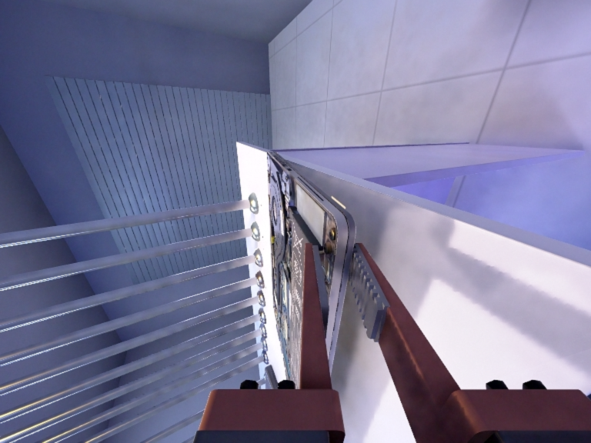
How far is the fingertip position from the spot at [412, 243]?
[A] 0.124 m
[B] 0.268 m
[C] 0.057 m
C
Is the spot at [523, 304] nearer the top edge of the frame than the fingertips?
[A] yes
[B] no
B
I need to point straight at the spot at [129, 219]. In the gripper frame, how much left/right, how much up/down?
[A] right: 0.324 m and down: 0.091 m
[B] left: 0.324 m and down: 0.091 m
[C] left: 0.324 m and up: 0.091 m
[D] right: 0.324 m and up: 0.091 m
B
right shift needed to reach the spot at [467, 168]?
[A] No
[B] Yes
B
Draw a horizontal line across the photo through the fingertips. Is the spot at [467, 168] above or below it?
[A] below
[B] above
B
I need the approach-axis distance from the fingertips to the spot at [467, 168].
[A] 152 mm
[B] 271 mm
B
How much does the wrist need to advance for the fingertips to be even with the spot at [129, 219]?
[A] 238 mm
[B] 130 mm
A
